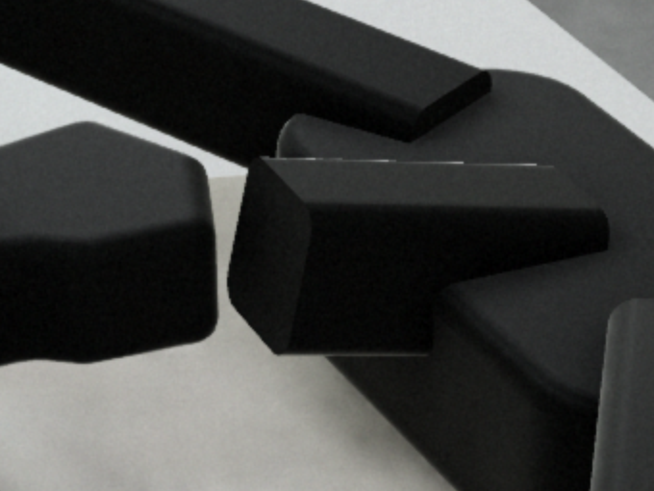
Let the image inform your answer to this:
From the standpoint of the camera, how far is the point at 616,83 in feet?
2.146

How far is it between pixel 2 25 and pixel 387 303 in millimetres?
109

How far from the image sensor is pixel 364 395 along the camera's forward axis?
49.1 cm

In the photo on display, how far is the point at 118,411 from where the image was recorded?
0.493 m

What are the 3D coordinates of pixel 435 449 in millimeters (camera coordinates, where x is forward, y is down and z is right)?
(471, 28, 15)

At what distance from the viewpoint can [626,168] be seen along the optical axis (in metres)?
0.492

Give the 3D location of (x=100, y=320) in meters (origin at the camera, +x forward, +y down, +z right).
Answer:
(0.446, 0.010, -0.029)

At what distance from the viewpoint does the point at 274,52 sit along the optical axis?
512 millimetres

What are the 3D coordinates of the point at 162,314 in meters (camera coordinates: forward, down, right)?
(0.449, 0.009, -0.022)

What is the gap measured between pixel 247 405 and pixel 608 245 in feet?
0.196

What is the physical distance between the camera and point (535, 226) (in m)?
0.464

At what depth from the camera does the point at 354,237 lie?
17.79 inches

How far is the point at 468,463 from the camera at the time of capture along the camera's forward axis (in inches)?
18.17

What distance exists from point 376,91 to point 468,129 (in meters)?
0.015

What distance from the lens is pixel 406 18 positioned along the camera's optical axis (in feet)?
2.243
